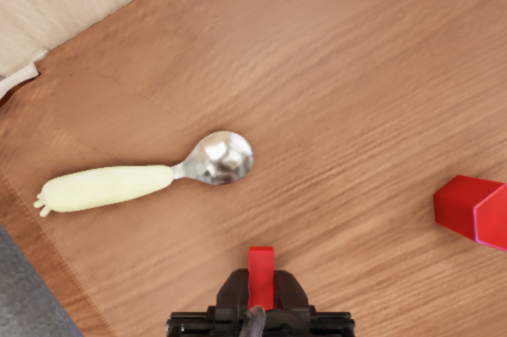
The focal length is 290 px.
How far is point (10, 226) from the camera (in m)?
0.207
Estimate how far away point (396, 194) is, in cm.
20.1
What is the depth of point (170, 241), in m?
0.209
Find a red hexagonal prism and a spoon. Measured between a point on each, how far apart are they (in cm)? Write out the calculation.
Red hexagonal prism: pixel (464, 200), depth ≈ 17.1 cm
Spoon: pixel (90, 187), depth ≈ 18.7 cm
Offset in the image plane ≈ 23.2 cm
Depth offset = 18.7 - 17.1 = 1.6 cm
Straight-line distance = √(offset in the image plane² + depth offset²) = √(23.2² + 1.6²) = 23.3 cm
